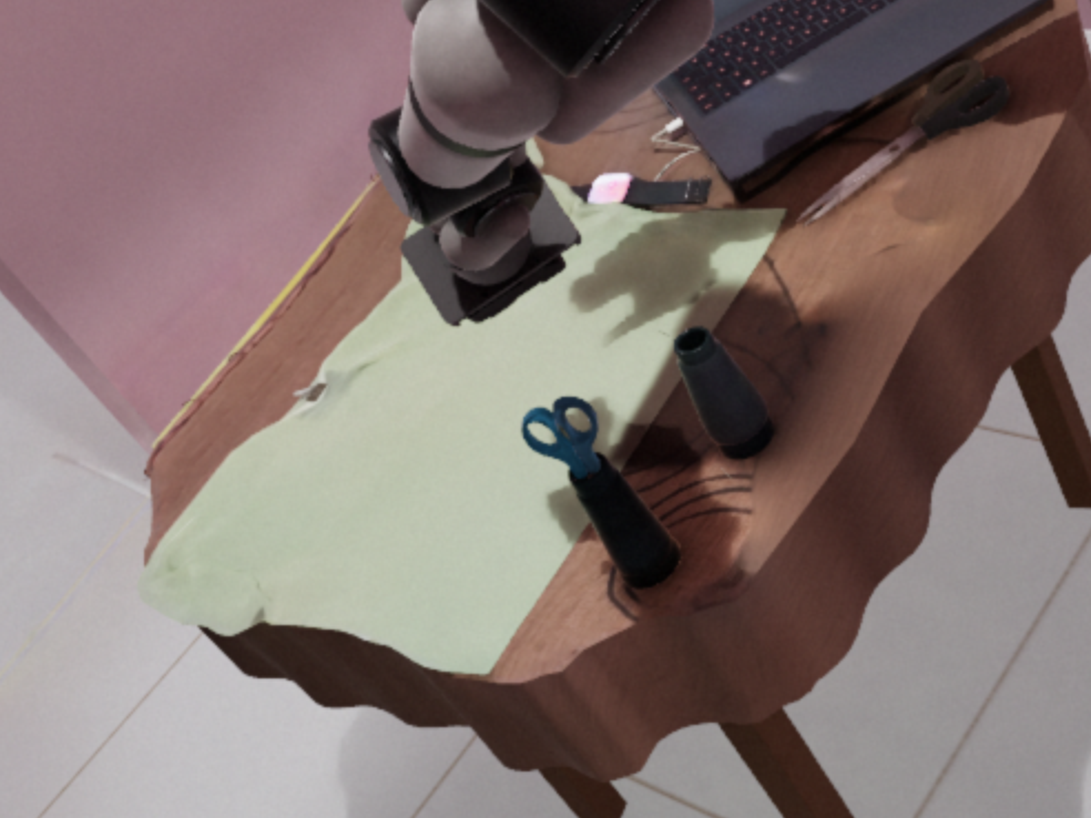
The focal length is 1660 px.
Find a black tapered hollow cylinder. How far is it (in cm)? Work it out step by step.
Pixel: (604, 506)
Edge pixels: (599, 537), (646, 505)
Size in the image = √((646 - 599)² + (537 - 505)²) = 57 px
Actual size ≈ 3.9 cm
Depth = focal length · actual size / size in the image = 1660 · 3.9 / 57 = 113.6 cm
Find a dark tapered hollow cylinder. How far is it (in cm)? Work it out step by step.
Pixel: (721, 420)
Edge pixels: (694, 405), (747, 379)
Size in the image = √((747 - 694)² + (405 - 379)²) = 59 px
Actual size ≈ 4.2 cm
Depth = focal length · actual size / size in the image = 1660 · 4.2 / 59 = 118.2 cm
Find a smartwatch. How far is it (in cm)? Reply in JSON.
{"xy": [659, 193], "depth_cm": 148.6}
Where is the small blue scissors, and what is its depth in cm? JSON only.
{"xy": [571, 455], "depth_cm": 110.2}
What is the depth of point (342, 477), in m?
1.406
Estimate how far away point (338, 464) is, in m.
1.423
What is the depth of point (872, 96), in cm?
142.7
